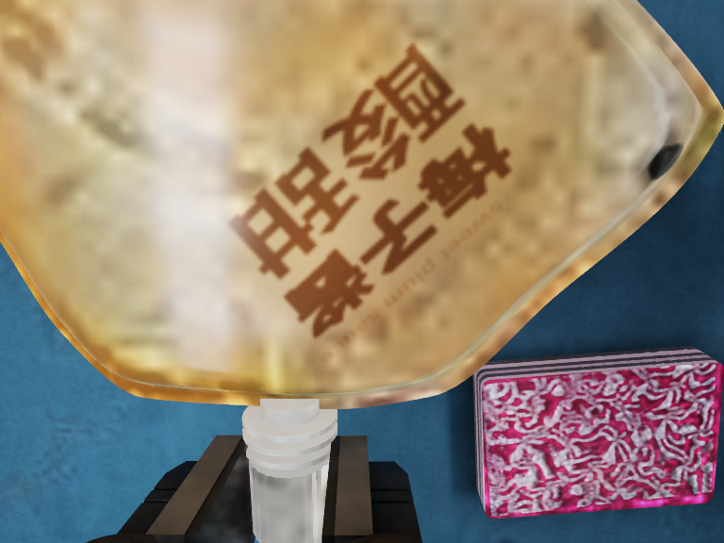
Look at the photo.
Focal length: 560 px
At what distance from the camera does the spot at pixel (x=605, y=120) appear?
A: 39 mm
B: 84 mm
B: 84 mm
Depth difference? the spot at pixel (x=698, y=199) vs. the spot at pixel (x=168, y=539).
A: 134 mm
B: 293 mm
A: 134 mm
depth from camera for the spot at pixel (x=326, y=153)
A: 47 mm
B: 154 mm
C: 85 mm
C: 85 mm
For the spot at pixel (x=518, y=433) and the spot at pixel (x=666, y=104), whose distance to the camera is larger?
A: the spot at pixel (x=666, y=104)
B: the spot at pixel (x=518, y=433)
B: the spot at pixel (x=518, y=433)
How far is the spot at pixel (x=326, y=153) away from the spot at pixel (x=518, y=433)?
A: 161 mm
B: 69 mm
C: 105 mm
D: 45 mm
A: 161 mm
Measure the straight-line distance from the spot at pixel (x=698, y=199) to the spot at pixel (x=666, y=104).
A: 145 mm
B: 49 mm
C: 85 mm
A: 145 mm
How far away does the spot at pixel (x=615, y=497) sit from the point where this was shot?
A: 112 mm
B: 420 mm
C: 217 mm
C: 217 mm
